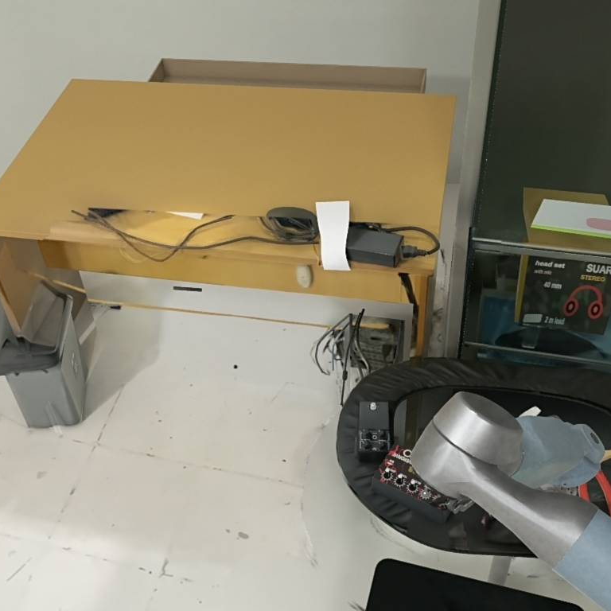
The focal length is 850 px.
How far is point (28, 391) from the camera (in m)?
2.22
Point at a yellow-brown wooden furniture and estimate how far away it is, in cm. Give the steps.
Pixel: (237, 276)
Endpoints: (40, 252), (400, 288)
Apparent span = sqrt((400 - 40)^2 + (288 - 252)^2) = 362 px
Real span: about 77.3 cm
Depth = focal length * real span / apparent span = 850 * 77.3 / 362 = 181.5 cm
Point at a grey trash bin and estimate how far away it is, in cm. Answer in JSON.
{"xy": [31, 391], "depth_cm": 221.9}
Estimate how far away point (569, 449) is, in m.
1.16
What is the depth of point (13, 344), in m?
2.13
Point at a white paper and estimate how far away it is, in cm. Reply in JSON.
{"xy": [332, 227], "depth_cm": 165.4}
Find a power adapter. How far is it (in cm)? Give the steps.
Pixel: (380, 241)
Endpoints: (346, 240), (417, 257)
Apparent span = sqrt((417 - 346)^2 + (257 - 240)^2) = 73 px
Real span: about 13.8 cm
Depth = focal length * real span / apparent span = 850 * 13.8 / 73 = 160.7 cm
